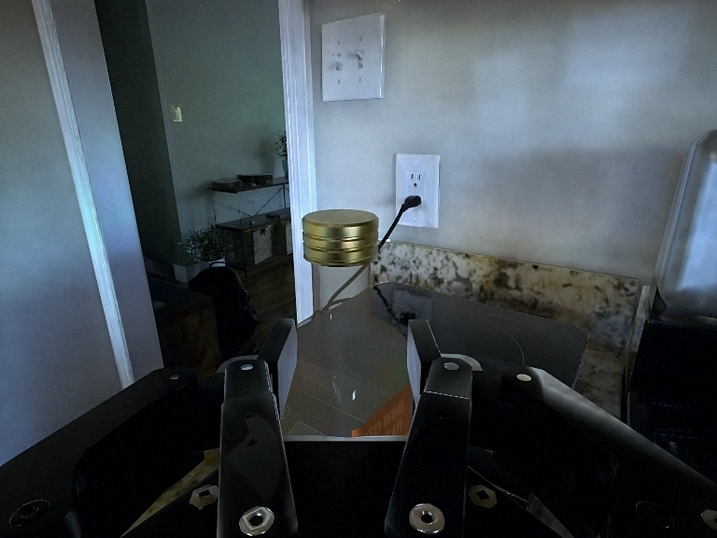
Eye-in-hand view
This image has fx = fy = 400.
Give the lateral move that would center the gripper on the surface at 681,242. 314 millimetres to the right
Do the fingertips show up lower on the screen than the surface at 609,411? no
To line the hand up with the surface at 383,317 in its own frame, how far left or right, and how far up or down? 34 millimetres to the right and 120 millimetres down
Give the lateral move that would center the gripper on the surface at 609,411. 276 millimetres to the right
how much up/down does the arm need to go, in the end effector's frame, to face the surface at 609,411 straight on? 192 millimetres down
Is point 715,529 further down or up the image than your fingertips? down
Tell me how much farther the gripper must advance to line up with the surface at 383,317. ~330 millimetres
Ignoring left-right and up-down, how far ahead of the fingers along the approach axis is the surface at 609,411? ~233 millimetres
